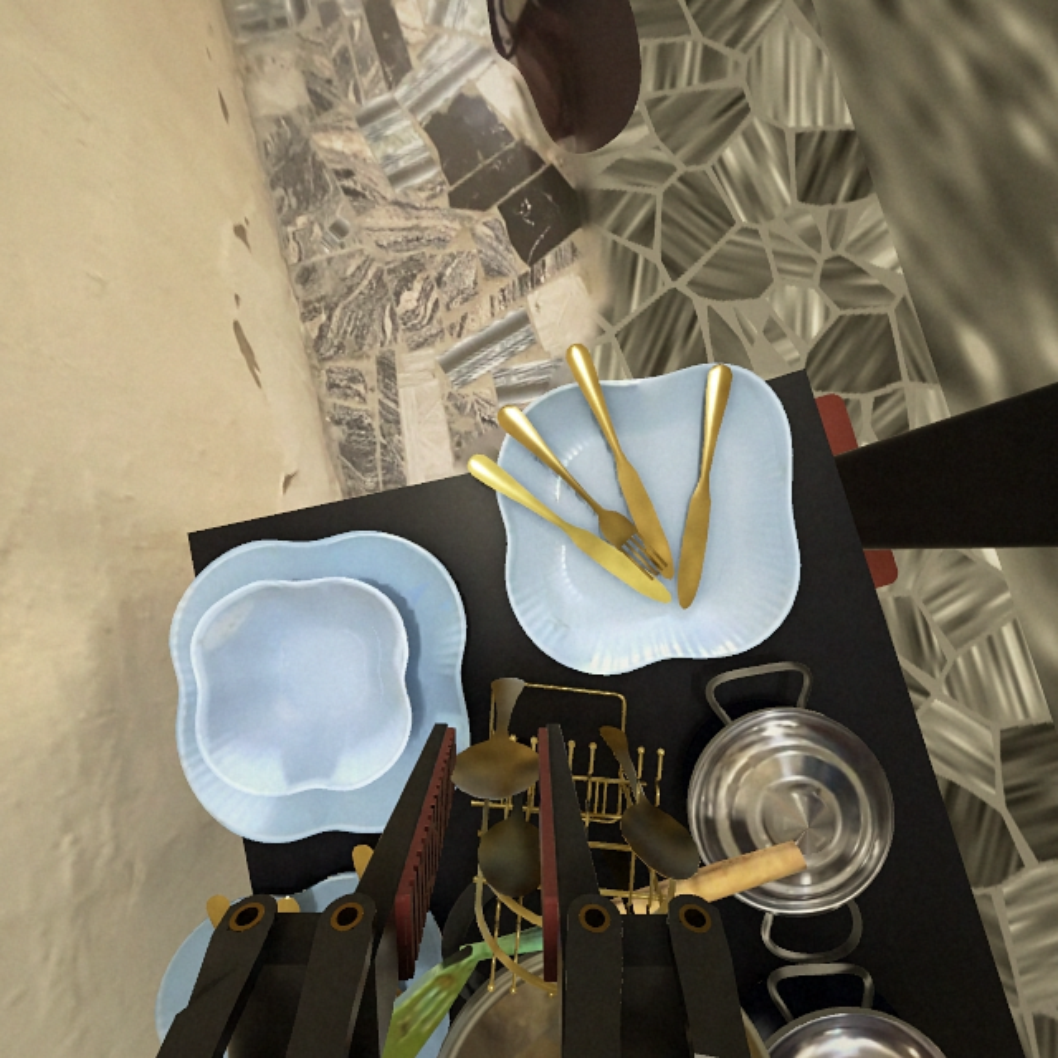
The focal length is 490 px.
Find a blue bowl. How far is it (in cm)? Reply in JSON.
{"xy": [301, 685], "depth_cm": 43.3}
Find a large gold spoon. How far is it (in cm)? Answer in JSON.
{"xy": [657, 835], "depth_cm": 25.2}
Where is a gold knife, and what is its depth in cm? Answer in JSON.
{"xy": [595, 397], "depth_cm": 42.2}
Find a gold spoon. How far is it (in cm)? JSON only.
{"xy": [473, 769], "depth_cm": 17.4}
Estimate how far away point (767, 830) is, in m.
0.361
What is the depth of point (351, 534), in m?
0.419
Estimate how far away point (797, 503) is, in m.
0.442
